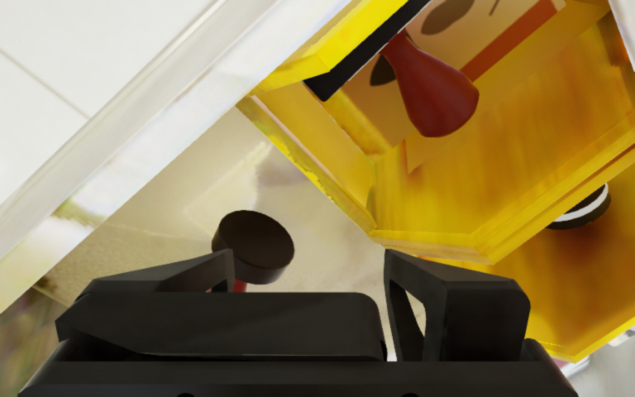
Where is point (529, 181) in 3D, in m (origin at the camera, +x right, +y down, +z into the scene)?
(0.084, -0.007, 0.182)

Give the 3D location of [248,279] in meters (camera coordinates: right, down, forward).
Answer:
(-0.035, 0.042, 0.237)

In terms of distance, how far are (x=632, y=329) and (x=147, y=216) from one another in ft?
1.062

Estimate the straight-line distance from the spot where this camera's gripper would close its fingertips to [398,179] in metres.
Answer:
0.076

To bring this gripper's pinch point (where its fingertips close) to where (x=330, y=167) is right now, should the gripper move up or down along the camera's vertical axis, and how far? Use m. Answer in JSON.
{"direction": "up", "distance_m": 0.042}

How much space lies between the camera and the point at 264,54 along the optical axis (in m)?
0.131

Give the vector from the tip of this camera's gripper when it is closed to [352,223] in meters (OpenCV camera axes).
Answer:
(0.025, -0.011, 0.100)

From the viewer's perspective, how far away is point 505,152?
0.200m

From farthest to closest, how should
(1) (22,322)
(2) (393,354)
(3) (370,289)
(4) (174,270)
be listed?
(2) (393,354)
(3) (370,289)
(1) (22,322)
(4) (174,270)

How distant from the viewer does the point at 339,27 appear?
0.424ft

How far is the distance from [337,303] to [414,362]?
0.88 inches

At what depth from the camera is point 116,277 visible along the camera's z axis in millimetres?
115

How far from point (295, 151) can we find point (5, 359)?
0.173 meters

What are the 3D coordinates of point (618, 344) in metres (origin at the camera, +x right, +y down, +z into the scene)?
(0.231, 0.112, 0.354)

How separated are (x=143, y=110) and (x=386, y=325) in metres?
0.250

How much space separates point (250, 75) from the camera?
0.438 feet

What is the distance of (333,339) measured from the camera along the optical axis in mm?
91

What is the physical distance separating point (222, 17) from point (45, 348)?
19.7 centimetres

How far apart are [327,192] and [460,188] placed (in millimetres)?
59

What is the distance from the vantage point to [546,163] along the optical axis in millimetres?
183

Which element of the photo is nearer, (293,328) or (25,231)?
(293,328)

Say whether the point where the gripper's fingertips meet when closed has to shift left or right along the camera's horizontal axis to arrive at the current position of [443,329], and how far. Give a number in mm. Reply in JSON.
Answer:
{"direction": "right", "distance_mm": 34}

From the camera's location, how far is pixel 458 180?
208mm

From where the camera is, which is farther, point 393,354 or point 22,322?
point 393,354

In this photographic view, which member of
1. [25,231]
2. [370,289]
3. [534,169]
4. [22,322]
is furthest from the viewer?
[370,289]

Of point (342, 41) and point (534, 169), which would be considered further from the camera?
point (534, 169)

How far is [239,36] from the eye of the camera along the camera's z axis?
0.129 m
